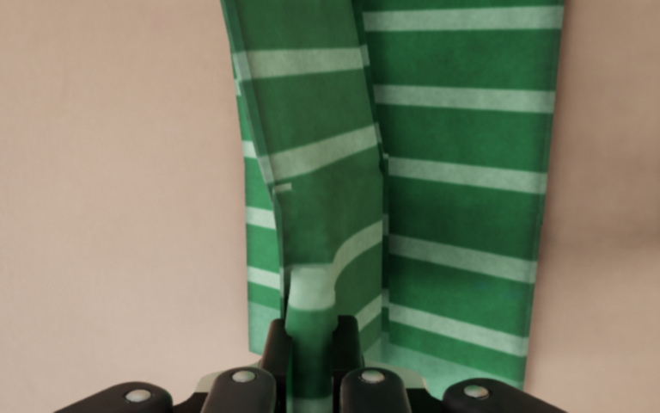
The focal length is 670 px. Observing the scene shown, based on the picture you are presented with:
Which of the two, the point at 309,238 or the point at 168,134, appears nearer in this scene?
the point at 309,238

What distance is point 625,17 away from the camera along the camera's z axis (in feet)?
0.66

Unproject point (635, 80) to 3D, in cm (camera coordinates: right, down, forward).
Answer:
(9.1, -3.8, 20.0)

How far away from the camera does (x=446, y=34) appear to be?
8.97 inches

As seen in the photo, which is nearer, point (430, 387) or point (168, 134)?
point (430, 387)

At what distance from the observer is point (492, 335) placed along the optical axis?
0.23m

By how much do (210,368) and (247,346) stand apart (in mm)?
30

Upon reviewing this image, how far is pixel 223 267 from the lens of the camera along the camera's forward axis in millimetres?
312

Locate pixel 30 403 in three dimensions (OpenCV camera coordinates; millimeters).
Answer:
(-192, 126, 429)

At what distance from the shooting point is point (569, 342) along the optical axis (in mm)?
222

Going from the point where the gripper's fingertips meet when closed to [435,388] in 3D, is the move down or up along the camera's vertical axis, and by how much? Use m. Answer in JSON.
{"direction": "down", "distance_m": 0.030}

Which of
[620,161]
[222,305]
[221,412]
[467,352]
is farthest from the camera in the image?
[222,305]

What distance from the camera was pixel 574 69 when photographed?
210 mm

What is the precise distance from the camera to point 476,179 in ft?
0.75

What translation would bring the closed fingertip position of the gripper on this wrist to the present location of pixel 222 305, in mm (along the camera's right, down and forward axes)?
(-47, 9, 144)

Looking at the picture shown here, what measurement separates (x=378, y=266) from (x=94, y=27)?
0.692 feet

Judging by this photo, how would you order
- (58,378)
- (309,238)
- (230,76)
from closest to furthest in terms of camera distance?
(309,238) → (230,76) → (58,378)

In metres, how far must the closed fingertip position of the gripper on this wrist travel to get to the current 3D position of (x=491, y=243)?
0.09

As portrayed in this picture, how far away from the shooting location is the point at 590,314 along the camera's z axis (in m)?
0.22

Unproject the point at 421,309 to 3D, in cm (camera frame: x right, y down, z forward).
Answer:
(3.4, 3.8, 24.7)

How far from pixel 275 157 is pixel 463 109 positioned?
8.7cm

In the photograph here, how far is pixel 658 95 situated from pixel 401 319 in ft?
0.38

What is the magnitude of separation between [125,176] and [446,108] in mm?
185

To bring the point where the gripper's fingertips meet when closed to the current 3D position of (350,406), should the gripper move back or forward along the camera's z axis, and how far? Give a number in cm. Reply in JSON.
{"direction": "back", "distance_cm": 5.7}

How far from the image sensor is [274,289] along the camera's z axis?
288 mm

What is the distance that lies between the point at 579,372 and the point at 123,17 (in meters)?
0.26

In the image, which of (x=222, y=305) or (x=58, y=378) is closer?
(x=222, y=305)
